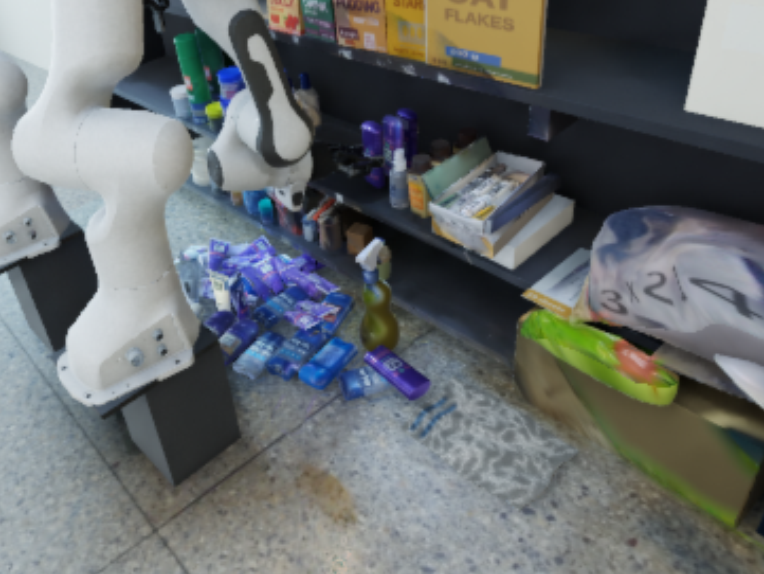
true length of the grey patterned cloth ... 23.5 cm.
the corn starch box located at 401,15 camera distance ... 109.2 cm.
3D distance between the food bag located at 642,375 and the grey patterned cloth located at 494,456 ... 28.6 cm.
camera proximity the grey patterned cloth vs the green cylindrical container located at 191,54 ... The grey patterned cloth.
